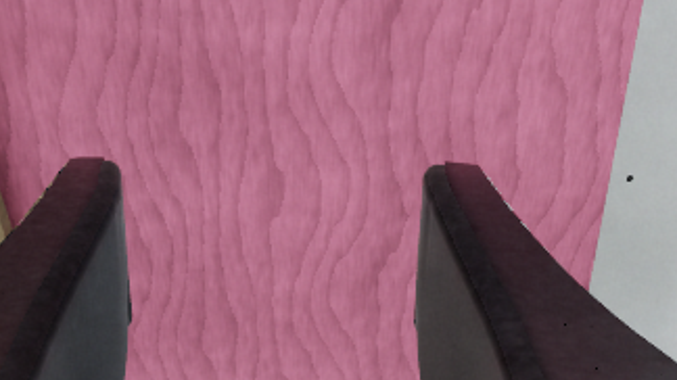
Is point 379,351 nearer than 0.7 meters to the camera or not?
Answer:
Yep.
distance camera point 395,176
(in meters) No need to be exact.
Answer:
0.25 meters.
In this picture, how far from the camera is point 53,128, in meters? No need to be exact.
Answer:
0.23 meters.
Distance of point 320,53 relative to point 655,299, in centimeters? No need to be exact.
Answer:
26 centimeters.
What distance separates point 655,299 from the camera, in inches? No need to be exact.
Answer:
18 inches.
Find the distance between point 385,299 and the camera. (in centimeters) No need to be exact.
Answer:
28 centimeters.
